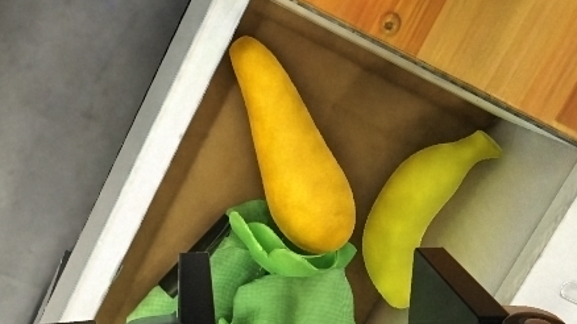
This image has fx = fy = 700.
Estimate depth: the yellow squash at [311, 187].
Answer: 316 mm.
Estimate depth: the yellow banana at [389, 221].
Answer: 353 mm.
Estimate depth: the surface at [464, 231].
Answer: 351 mm.
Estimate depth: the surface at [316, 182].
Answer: 317 mm.
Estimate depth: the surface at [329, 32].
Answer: 330 mm.
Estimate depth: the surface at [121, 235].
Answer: 271 mm.
